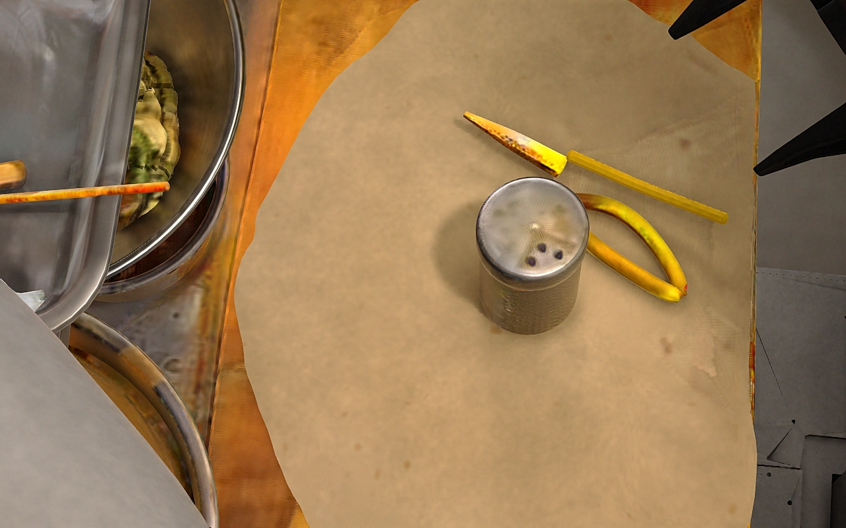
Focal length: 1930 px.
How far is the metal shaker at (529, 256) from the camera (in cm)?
111.1
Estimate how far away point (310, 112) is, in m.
1.261
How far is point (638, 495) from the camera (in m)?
1.178
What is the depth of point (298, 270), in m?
1.225
